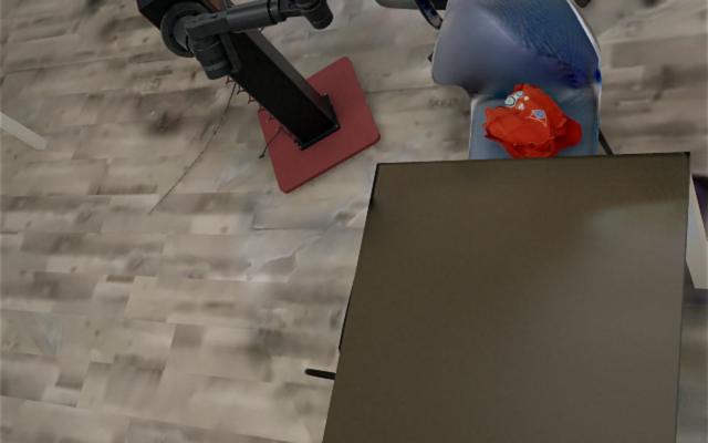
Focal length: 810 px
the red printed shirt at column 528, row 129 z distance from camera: 228 cm
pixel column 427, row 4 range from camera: 267 cm
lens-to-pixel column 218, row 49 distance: 225 cm
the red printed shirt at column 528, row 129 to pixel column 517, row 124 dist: 3 cm
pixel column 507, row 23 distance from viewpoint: 226 cm
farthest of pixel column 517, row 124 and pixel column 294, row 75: Pixel column 294, row 75
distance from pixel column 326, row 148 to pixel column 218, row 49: 106 cm
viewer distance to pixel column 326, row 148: 325 cm
